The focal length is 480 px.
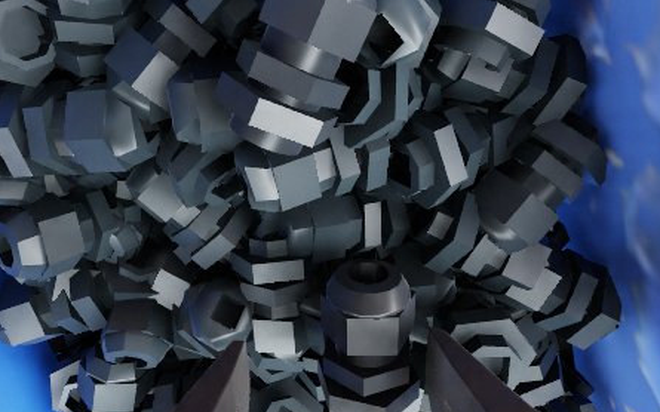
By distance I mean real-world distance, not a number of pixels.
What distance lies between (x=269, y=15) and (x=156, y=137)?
0.043m

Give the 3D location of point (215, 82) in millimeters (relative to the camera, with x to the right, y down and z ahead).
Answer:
(-22, -24, 91)

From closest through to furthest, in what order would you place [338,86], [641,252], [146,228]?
[338,86]
[641,252]
[146,228]

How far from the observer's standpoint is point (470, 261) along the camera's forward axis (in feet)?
0.379

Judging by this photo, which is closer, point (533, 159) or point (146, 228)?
point (533, 159)

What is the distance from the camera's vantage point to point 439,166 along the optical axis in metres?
0.101

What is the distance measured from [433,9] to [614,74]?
3.9cm

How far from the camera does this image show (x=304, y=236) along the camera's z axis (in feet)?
0.371

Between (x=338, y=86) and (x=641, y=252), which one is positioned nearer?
(x=338, y=86)

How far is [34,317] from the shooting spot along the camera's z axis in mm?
126

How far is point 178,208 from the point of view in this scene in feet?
0.378

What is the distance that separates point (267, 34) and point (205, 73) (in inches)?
0.70

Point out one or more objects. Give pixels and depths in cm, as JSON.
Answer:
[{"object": "black cable gland", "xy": [373, 319], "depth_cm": 9.9}]

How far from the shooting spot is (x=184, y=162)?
10.3 centimetres

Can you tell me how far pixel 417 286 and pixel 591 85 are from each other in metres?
0.060

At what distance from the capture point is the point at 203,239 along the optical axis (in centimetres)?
12.1

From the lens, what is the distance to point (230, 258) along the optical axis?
0.409 feet

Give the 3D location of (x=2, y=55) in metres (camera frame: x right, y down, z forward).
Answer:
(-0.064, -0.030, 0.088)
